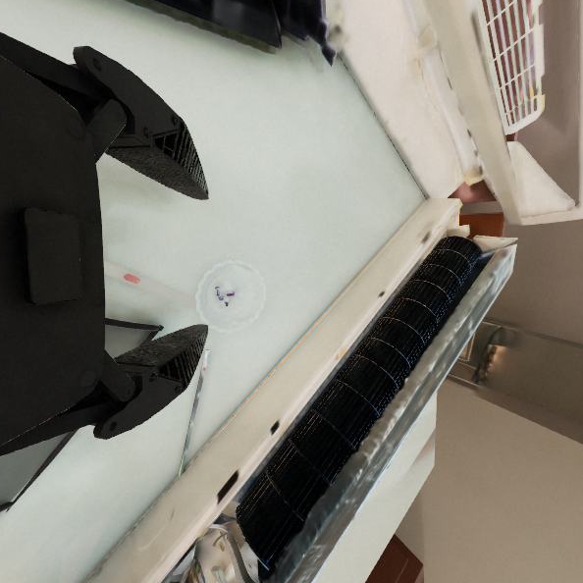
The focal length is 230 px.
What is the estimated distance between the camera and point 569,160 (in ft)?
3.506

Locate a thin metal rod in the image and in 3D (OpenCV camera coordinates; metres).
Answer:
(200, 379), at (-0.109, 0.107, 0.284)

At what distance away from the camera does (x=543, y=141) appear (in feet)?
3.613

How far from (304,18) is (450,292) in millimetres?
445

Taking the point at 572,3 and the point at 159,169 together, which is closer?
the point at 159,169

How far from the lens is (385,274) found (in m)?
0.407

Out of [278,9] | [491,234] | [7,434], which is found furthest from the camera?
[491,234]

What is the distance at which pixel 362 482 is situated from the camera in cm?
28.6

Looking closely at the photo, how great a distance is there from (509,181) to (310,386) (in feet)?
1.492

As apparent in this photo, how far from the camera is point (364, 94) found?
13.86 inches

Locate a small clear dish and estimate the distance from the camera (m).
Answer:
(242,307), 0.302 m

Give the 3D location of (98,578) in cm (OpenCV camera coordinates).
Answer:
(-20.7, 30.9, 25.1)

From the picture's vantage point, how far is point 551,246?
4.088ft

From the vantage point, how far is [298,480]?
0.962ft

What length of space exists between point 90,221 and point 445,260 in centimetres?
54.4

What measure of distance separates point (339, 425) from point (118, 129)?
36.8 centimetres

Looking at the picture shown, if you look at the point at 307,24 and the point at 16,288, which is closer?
the point at 16,288

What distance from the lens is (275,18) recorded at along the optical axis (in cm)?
23.2

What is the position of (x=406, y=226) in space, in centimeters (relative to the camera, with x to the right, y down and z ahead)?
(24.0, -13.4, 48.6)
